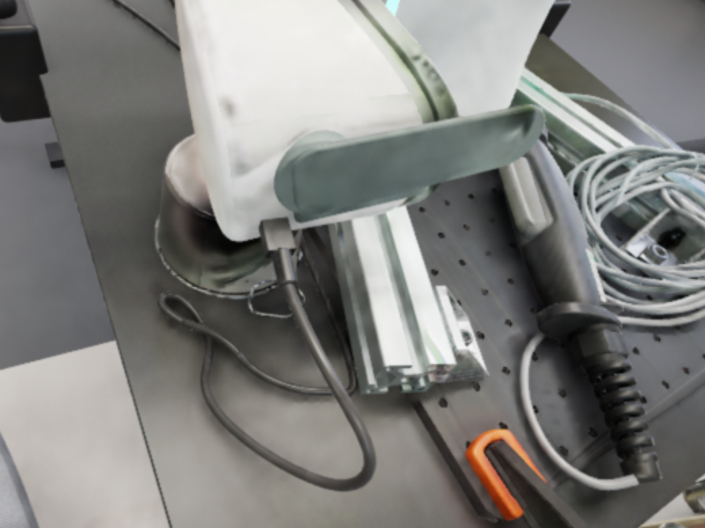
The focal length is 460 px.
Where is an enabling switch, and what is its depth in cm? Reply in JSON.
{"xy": [549, 220], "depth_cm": 30.8}
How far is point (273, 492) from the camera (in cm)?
22.4
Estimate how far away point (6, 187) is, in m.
1.128
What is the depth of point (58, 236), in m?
1.084
